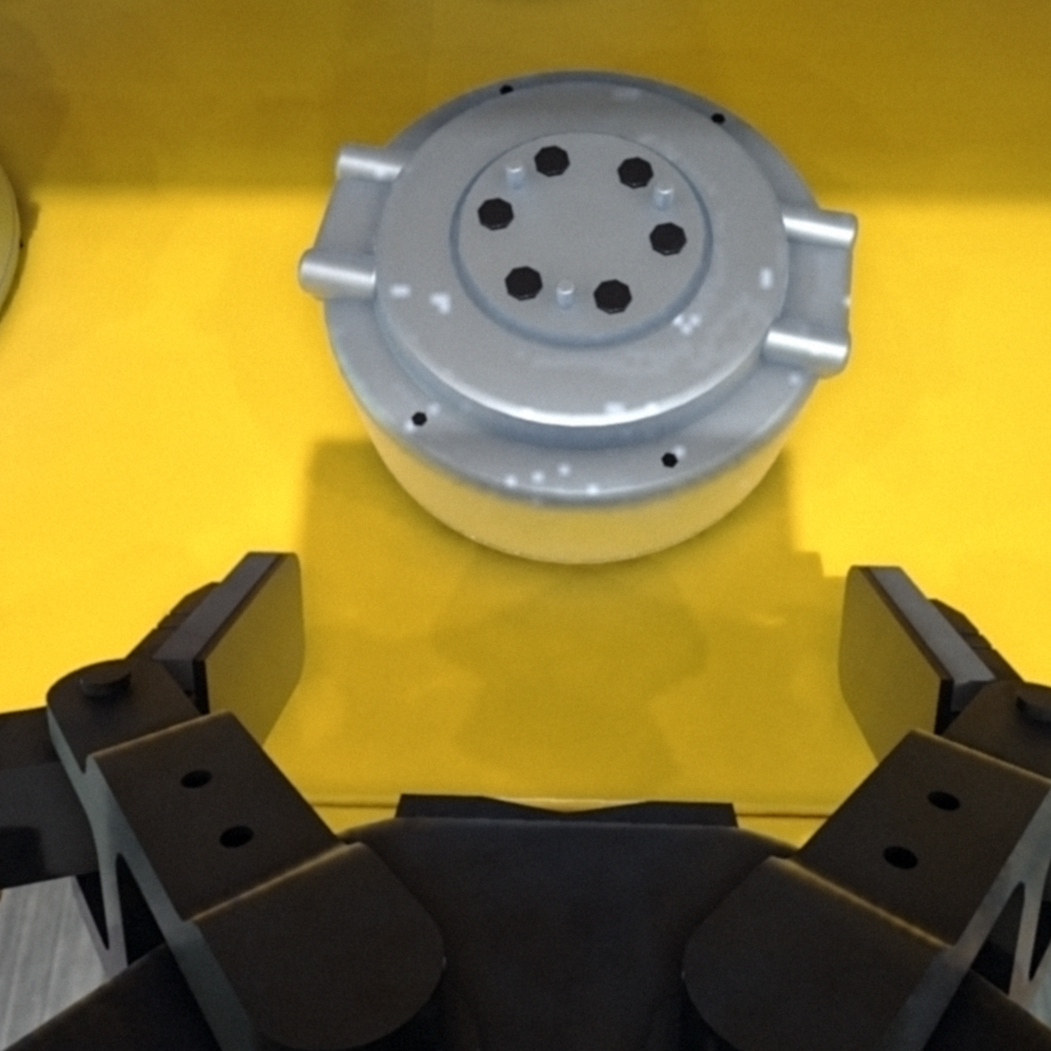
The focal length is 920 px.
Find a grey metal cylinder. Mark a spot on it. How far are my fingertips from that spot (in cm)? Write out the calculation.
Where the fingertips would meet: pixel (570, 598), depth ≈ 15.1 cm
Grey metal cylinder: pixel (634, 269), depth ≈ 15.5 cm
Ahead = object depth - fingertip depth = 15.5 - 15.1 = 0.4 cm
Right of the fingertips ≈ 1.1 cm
Down from the fingertips ≈ -5.5 cm
Distance = sqrt(ahead^2 + right^2 + down^2) = sqrt(0.4^2 + 1.1^2 + (-5.5)^2) = 5.6 cm
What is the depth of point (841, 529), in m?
0.184
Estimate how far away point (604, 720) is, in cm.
17.0
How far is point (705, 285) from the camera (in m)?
0.156
